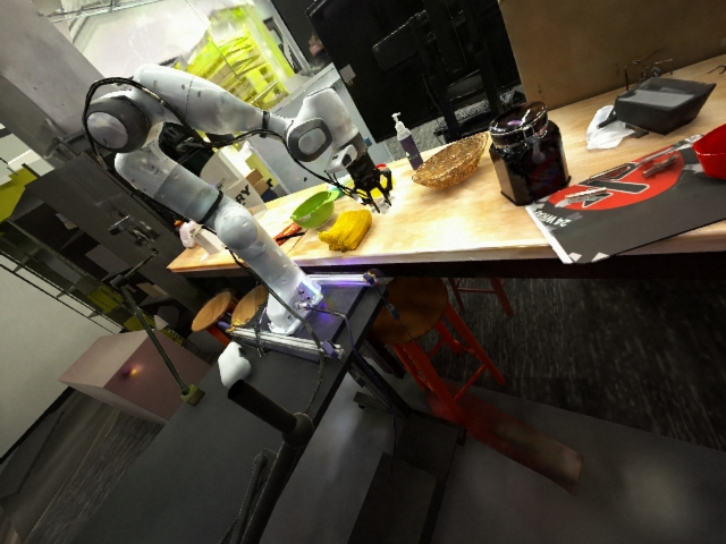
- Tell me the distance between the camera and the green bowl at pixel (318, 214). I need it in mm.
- roughly 1166 mm
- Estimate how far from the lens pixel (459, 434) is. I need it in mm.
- roughly 1263 mm
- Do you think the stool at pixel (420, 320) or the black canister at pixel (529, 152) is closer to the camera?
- the black canister
